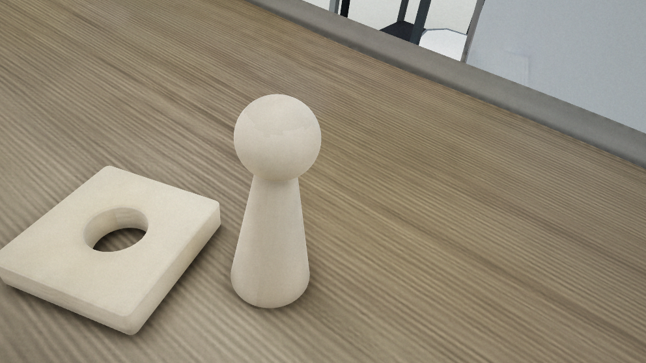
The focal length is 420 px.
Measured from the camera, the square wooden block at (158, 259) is 0.12m away.
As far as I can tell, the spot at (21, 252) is 0.11m from the camera.
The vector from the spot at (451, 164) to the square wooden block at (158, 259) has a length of 0.13m.
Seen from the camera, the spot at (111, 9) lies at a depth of 0.27m.
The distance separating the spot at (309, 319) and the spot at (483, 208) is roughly 0.09m.
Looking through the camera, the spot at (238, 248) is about 0.12m away.
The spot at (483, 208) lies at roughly 0.16m from the camera.
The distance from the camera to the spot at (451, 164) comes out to 0.18m.
